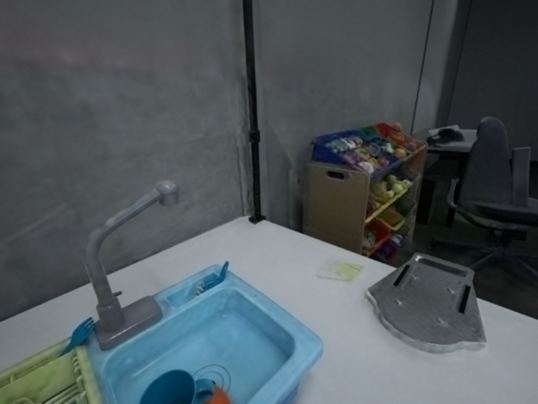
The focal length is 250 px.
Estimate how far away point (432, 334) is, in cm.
41.8
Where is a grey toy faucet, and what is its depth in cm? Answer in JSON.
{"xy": [126, 322], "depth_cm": 35.0}
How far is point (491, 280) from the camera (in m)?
1.504
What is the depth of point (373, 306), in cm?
50.6
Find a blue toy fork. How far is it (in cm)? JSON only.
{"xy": [76, 338], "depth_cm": 32.9}
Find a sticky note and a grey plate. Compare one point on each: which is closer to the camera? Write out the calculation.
Sticky note: pixel (332, 271), depth ≈ 61.0 cm
Grey plate: pixel (444, 306), depth ≈ 47.2 cm
Compare the depths: 47.2 < 61.0
Closer to the camera: grey plate
